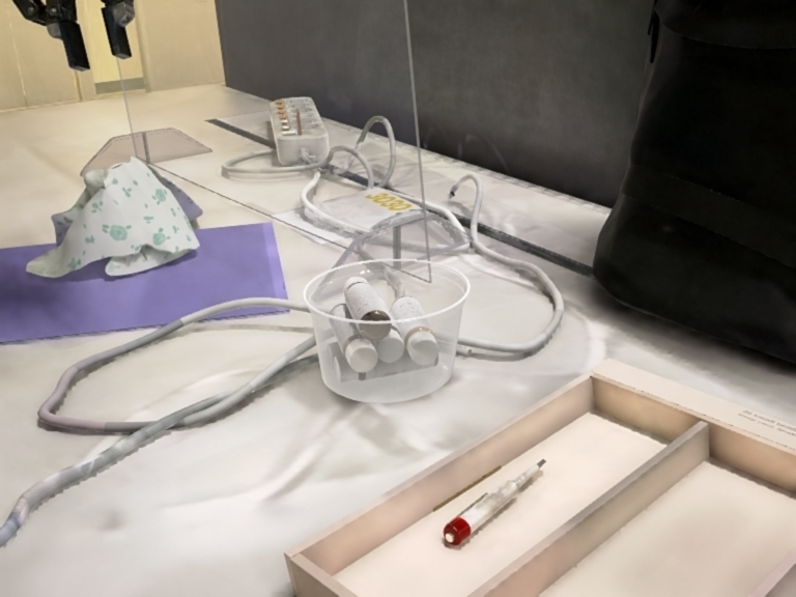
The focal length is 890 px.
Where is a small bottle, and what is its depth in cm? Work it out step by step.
Position in the image: (363, 297)
Endpoints: (349, 311), (377, 295)
Size in pixels = sqrt((377 - 349)^2 + (311 - 295)^2) = 32 px
True size ≈ 2.4 cm
Distance = focal length * true size / size in pixels = 890 * 2.4 / 32 = 66.8 cm
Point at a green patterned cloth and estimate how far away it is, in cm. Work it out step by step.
Position in the image: (137, 204)
Endpoints: (92, 170), (125, 274)
Size in pixels = sqrt((125 - 92)^2 + (274 - 170)^2) = 109 px
True size ≈ 11.2 cm
Distance = focal length * true size / size in pixels = 890 * 11.2 / 109 = 91.4 cm
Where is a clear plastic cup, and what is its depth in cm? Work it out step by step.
Position in the image: (363, 364)
Endpoints: (314, 331), (459, 331)
Size in pixels = 459 - 314 = 145 px
True size ≈ 10.5 cm
Distance = focal length * true size / size in pixels = 890 * 10.5 / 145 = 64.4 cm
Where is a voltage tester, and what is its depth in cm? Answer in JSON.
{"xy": [481, 509], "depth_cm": 51.2}
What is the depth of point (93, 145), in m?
1.44
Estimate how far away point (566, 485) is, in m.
0.55
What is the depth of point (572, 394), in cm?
60.8
